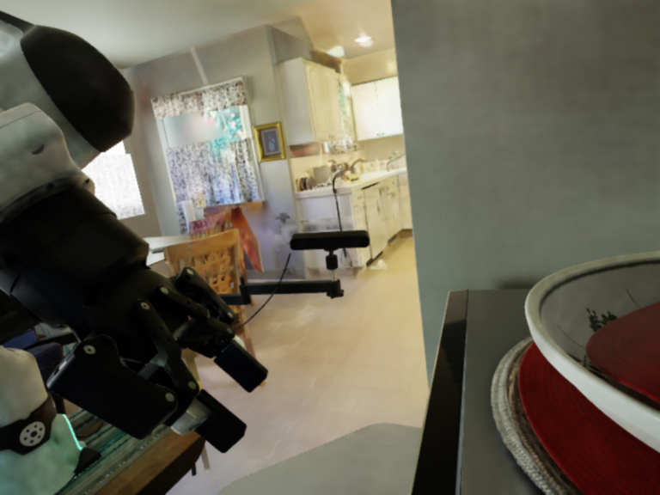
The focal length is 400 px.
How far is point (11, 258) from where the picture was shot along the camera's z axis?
8.50 inches

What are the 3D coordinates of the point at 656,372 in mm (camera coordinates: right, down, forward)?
(170, 65, 208)

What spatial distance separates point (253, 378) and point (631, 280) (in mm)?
373

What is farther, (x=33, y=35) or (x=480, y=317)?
(x=480, y=317)

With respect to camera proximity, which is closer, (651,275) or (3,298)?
(3,298)

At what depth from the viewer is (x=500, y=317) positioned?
0.496 m

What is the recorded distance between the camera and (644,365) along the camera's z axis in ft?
0.724

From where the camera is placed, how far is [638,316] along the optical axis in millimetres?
327

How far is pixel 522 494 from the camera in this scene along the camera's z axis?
251 mm

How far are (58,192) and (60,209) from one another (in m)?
0.017

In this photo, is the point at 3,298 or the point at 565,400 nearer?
the point at 3,298

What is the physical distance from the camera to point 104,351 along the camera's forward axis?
0.204m

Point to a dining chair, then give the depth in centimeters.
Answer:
(184, 248), 190.4 centimeters

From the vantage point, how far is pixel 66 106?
30.5 centimetres

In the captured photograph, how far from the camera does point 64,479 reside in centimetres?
67.2

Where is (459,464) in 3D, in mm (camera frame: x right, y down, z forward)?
(96, 161, 295)

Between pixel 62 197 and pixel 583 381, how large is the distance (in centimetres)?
31.6

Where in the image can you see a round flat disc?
(497, 391)

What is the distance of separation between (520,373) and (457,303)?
21.3 cm
